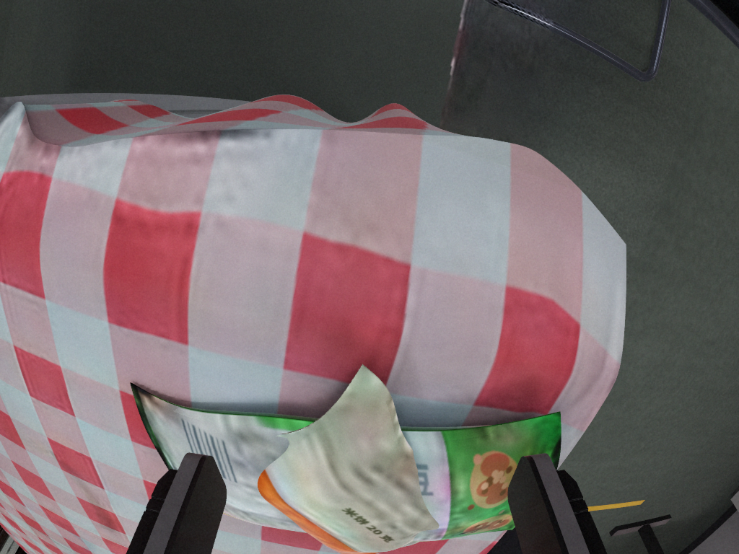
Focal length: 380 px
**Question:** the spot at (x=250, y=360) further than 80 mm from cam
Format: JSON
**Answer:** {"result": true}

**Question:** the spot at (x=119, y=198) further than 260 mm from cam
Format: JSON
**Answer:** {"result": false}

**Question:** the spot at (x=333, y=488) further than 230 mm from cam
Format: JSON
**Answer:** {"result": false}

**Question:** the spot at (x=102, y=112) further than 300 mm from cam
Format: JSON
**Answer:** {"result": false}

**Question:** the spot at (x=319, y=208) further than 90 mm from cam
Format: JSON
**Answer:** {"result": true}

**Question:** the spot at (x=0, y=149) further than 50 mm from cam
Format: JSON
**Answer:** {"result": true}

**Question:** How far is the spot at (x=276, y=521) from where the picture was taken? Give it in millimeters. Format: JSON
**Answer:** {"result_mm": 161}

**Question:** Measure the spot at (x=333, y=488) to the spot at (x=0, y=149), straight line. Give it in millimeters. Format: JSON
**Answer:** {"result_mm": 237}

